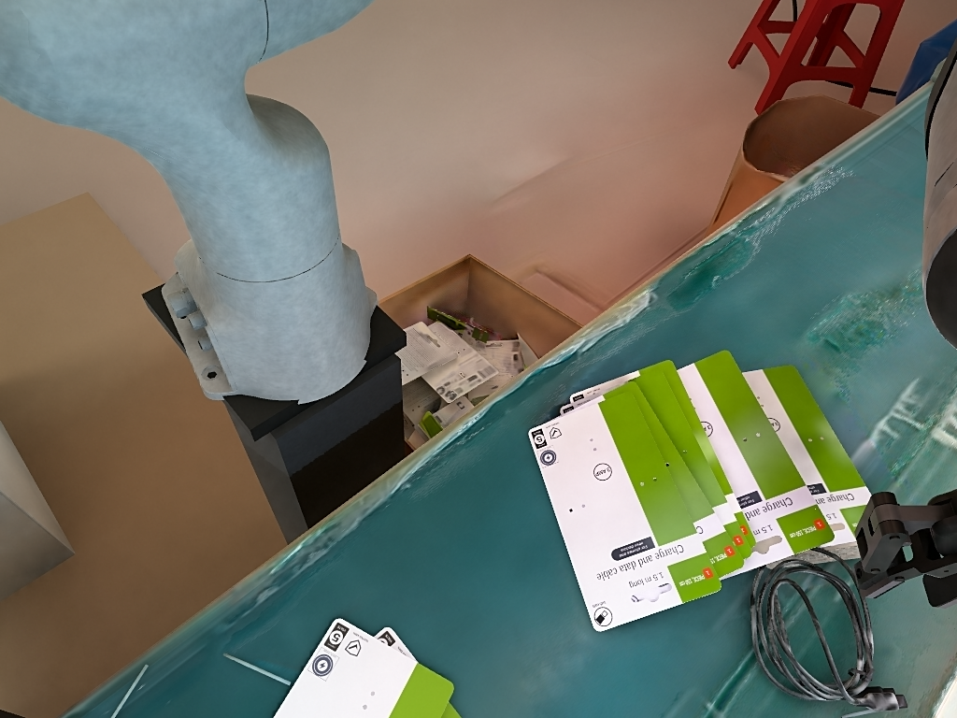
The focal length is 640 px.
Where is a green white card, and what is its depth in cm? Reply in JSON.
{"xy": [735, 415], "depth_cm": 53.9}
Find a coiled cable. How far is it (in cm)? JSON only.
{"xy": [878, 699], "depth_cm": 43.0}
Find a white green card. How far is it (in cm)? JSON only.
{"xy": [637, 531], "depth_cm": 50.8}
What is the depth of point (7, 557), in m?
1.083
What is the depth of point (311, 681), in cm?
44.5
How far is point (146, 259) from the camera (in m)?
1.675
